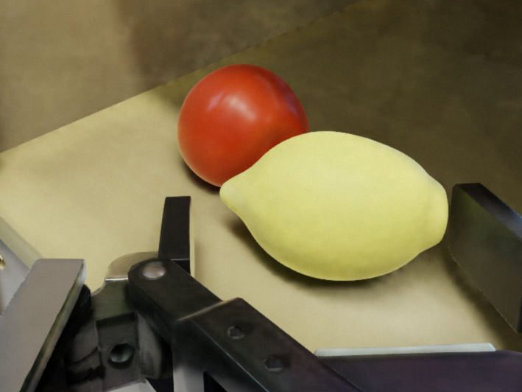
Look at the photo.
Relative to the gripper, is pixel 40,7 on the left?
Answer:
Yes
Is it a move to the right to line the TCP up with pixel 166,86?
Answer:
No
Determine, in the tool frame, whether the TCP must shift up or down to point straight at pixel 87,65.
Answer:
up
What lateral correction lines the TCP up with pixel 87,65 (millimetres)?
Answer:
75 left
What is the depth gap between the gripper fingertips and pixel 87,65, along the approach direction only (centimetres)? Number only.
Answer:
5.9
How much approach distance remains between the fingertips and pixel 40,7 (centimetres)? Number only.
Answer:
3.9
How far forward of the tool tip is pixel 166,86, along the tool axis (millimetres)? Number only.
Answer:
91
